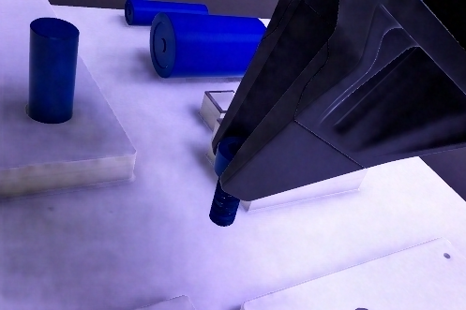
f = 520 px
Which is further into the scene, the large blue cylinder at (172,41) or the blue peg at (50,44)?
The large blue cylinder is the more distant one.
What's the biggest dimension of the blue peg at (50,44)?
I make the blue peg at (50,44) about 0.039 metres.
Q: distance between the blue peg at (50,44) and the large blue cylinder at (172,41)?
The distance is about 0.085 metres.
